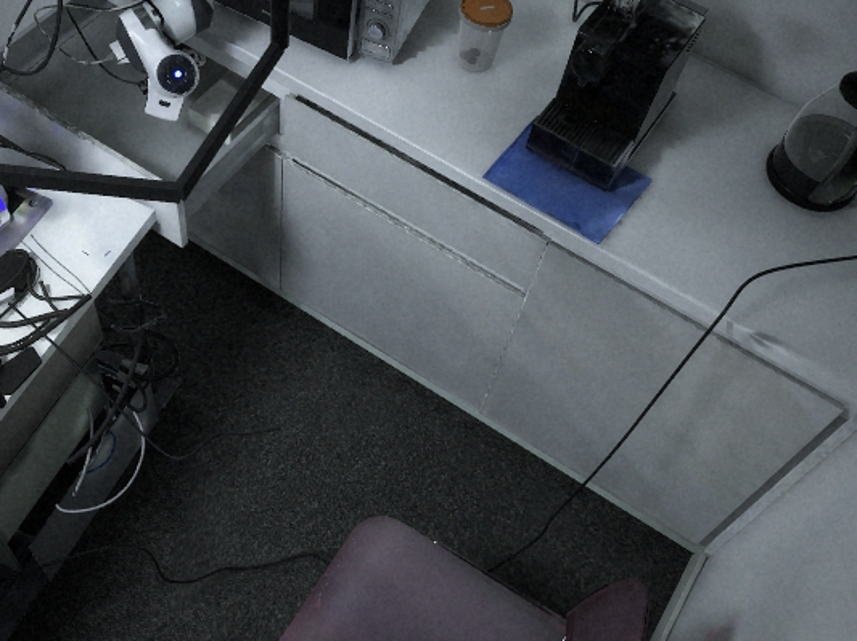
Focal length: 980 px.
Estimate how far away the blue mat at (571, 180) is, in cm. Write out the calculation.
Real span ≈ 24.9 cm
Edge pixels: (509, 144), (625, 212)
Apparent span = √((625 - 509)² + (212 - 144)²) = 134 px
Distance from the camera = focal length · real span / apparent span = 980 · 24.9 / 134 = 182.1 cm
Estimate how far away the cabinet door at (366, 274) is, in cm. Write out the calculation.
Real span ≈ 59.7 cm
Edge pixels: (281, 225), (503, 353)
Apparent span = √((503 - 281)² + (353 - 225)²) = 256 px
Distance from the camera = focal length · real span / apparent span = 980 · 59.7 / 256 = 228.5 cm
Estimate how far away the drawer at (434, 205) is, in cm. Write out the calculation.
Real span ≈ 59.6 cm
Edge pixels: (284, 121), (538, 263)
Apparent span = √((538 - 284)² + (263 - 121)²) = 291 px
Distance from the camera = focal length · real span / apparent span = 980 · 59.6 / 291 = 200.7 cm
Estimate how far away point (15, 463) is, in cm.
189.2
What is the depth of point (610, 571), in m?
2.365
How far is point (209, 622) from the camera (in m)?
2.208
